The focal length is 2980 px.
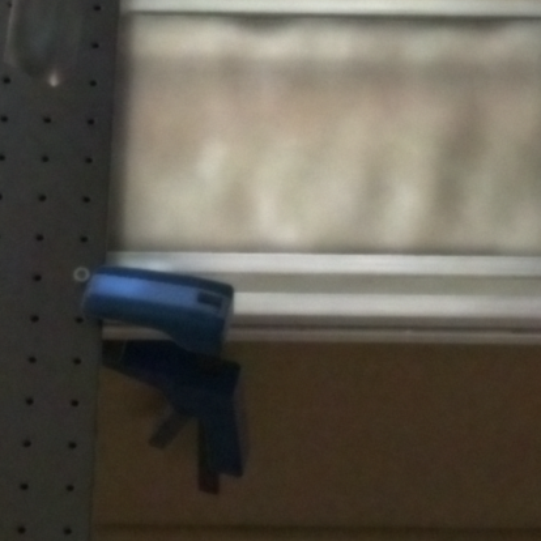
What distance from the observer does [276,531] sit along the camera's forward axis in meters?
2.089

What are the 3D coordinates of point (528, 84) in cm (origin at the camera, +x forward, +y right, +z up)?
(178.2, 15.4, 11.1)

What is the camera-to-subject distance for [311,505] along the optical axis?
2.049 m

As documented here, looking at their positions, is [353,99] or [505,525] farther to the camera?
[505,525]

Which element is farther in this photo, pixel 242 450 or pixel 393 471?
pixel 393 471

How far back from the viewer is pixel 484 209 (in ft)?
5.740

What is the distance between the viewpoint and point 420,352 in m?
1.803

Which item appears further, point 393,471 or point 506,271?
point 393,471

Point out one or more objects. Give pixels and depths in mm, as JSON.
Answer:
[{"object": "blue bar clamp", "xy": [184, 377], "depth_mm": 1758}]

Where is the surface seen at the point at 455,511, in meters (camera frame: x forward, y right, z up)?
(2.059, 0.128, -0.166)

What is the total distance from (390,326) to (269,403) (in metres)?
0.161

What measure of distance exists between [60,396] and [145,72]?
0.723 feet

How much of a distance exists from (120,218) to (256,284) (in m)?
0.090

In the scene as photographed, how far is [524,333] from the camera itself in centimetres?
173.9

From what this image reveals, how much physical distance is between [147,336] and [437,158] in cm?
20.0

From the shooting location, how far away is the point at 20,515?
1646 millimetres

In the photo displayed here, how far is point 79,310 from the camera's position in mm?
1698

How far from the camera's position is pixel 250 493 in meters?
2.028
